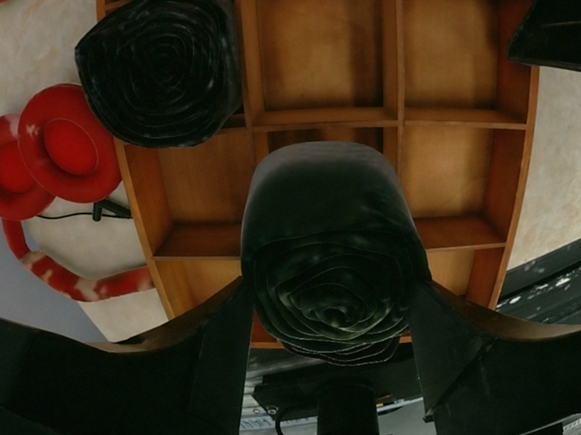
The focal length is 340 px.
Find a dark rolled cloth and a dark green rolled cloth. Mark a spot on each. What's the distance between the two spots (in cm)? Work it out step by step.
Dark rolled cloth: at (180, 61), depth ≈ 15.4 cm
Dark green rolled cloth: at (295, 268), depth ≈ 11.9 cm
Offset in the image plane ≈ 11.1 cm
Depth offset = 15.4 − 11.9 = 3.5 cm
Straight-line distance = √(offset in the image plane² + depth offset²) = √(11.1² + 3.5²) = 11.6 cm
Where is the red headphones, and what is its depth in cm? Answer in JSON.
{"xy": [78, 147], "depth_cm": 19.7}
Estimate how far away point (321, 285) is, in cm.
12.4
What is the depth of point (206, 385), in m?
0.082
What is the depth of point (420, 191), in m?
0.249
